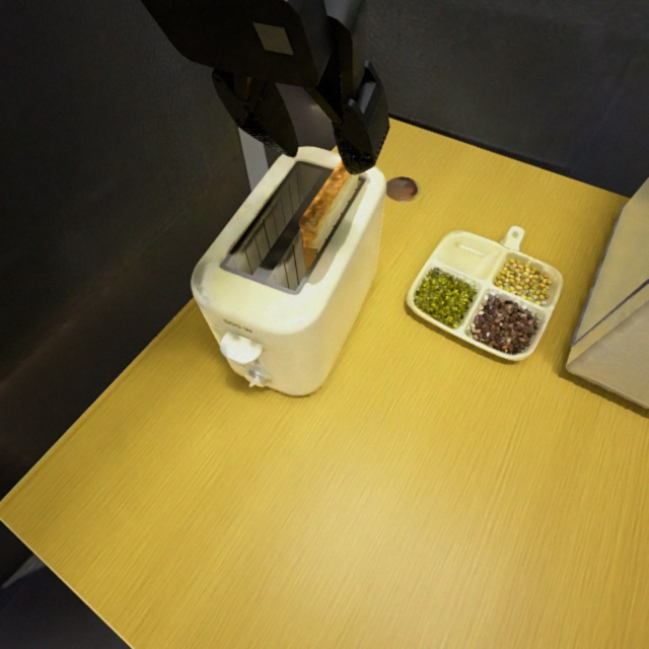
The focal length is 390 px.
pixel x=235, y=91/the white divided plate at x=478, y=254 closer to camera: pixel x=235, y=91
the cream toaster at x=262, y=280 camera distance: 34.1 cm
camera-to-pixel x=242, y=294 distance: 33.1 cm
pixel x=475, y=282 depth value: 51.4 cm
depth to pixel x=628, y=338: 36.1 cm
depth reading for pixel x=497, y=322: 48.4 cm
